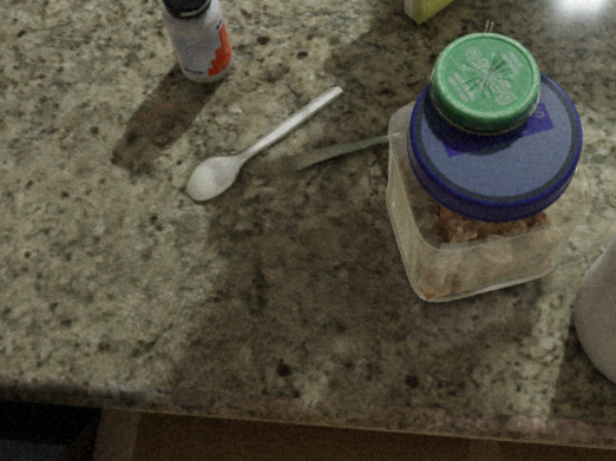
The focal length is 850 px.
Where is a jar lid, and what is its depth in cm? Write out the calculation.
Location: (467, 87)
Opposite edges: (429, 84), (540, 84)
Apparent size = 540 - 429 = 111 px
Actual size ≈ 7.2 cm
Distance from the camera = focal length * actual size / apparent size = 850 * 7.2 / 111 = 55.1 cm
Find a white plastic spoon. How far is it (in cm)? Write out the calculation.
Location: (210, 185)
Opposite edges: (189, 194), (327, 90)
Apparent size = sqrt((327 - 189)^2 + (194 - 90)^2) = 173 px
Actual size ≈ 15.7 cm
Distance from the camera = focal length * actual size / apparent size = 850 * 15.7 / 173 = 77.1 cm
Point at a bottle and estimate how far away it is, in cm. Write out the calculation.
Location: (198, 60)
Opposite edges: (172, 47), (226, 32)
Apparent size = sqrt((226 - 172)^2 + (47 - 32)^2) = 56 px
Actual size ≈ 4.9 cm
Distance from the camera = focal length * actual size / apparent size = 850 * 4.9 / 56 = 74.4 cm
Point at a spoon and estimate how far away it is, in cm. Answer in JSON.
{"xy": [325, 153], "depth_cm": 74.5}
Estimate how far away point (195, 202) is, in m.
0.738
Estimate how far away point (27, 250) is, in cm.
72.4
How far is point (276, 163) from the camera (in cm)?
75.2
